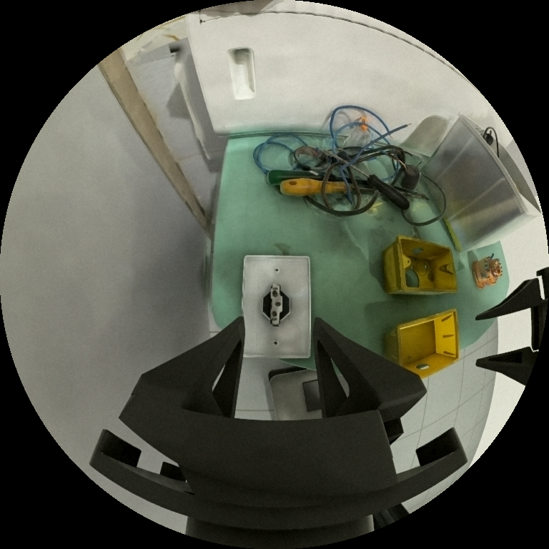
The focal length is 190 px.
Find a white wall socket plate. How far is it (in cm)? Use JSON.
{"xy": [282, 317], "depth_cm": 19.6}
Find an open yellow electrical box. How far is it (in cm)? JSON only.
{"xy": [431, 284], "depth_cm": 21.5}
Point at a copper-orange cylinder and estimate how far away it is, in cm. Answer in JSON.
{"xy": [482, 269], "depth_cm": 19.3}
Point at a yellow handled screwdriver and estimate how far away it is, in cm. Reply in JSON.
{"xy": [297, 186], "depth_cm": 22.8}
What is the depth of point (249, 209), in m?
0.246
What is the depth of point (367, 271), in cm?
22.3
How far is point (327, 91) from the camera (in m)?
0.175
